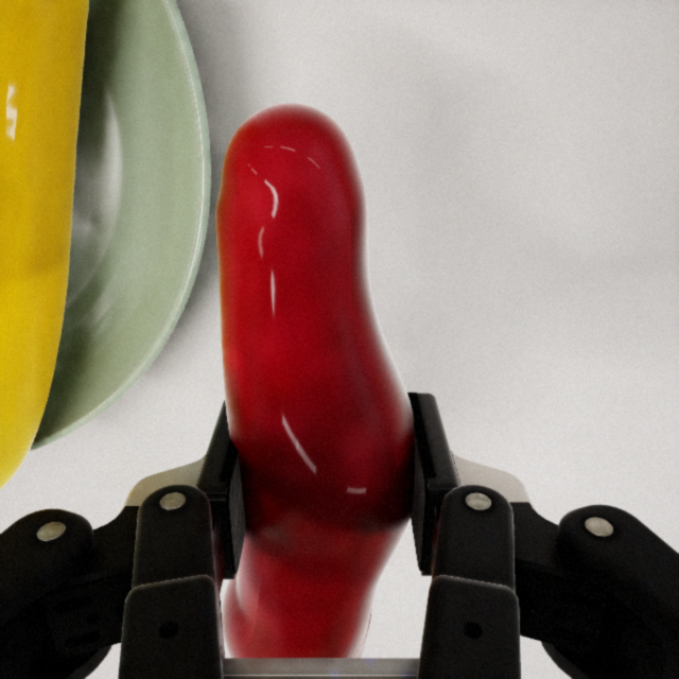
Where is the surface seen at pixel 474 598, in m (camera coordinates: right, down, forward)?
(0.018, 0.034, 0.082)

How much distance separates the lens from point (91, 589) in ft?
0.327

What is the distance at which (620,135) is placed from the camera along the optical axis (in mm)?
189

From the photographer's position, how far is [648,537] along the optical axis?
0.323 feet

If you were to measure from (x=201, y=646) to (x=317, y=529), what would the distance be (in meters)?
0.048

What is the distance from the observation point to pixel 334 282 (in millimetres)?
115

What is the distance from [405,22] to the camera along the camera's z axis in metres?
0.177

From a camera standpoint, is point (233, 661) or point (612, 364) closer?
point (233, 661)

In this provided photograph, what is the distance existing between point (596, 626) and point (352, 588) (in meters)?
0.049

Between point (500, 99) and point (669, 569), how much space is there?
0.140m

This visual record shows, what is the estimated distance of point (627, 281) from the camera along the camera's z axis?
0.207 metres

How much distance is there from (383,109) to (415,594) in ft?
0.619

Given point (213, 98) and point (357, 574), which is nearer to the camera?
point (357, 574)

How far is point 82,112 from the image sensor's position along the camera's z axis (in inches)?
7.22

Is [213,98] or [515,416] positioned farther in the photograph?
[515,416]

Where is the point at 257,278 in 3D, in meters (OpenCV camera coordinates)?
(-0.015, -0.011, 0.114)

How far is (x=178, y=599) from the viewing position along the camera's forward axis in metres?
0.082
